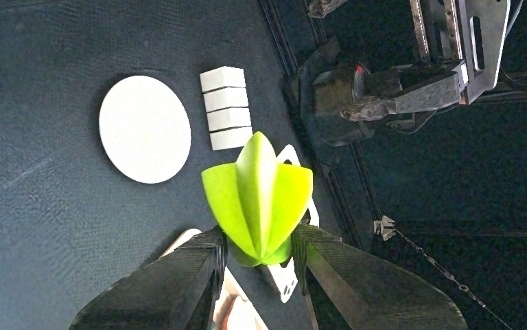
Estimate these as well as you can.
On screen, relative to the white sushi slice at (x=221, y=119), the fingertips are lower.
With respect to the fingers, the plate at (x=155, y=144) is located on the left.
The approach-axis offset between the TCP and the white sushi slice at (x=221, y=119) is 25.2 cm.
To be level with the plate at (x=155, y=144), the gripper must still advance 19.2 cm.
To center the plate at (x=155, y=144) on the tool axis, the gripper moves 9.4 cm left and 3.6 cm down.
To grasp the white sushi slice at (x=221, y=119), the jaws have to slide left.
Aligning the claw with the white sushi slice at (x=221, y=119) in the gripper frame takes 3.3 cm left and 3.0 cm down.
